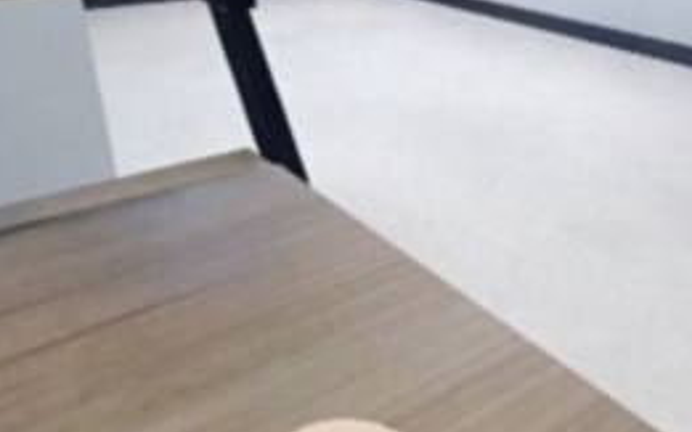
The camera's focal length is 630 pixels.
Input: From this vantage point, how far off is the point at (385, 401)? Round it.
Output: The depth is 23 centimeters.
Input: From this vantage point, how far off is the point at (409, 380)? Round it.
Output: The depth is 24 centimeters.
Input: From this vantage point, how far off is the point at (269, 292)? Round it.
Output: The depth is 29 centimeters.
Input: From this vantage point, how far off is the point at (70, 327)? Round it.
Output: The depth is 27 centimeters.
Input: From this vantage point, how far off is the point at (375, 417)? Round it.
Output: The depth is 22 centimeters.
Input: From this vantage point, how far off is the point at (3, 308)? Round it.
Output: The depth is 28 centimeters.
